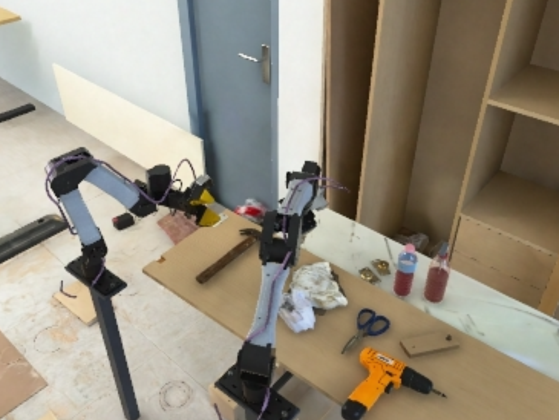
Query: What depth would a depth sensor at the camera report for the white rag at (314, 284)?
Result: 1.64 meters
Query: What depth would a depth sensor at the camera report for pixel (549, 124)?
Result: 2.15 meters
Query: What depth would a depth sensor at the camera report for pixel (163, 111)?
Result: 3.13 meters
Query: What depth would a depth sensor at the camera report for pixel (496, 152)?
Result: 2.22 meters
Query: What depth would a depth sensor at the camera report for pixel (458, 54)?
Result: 2.25 meters
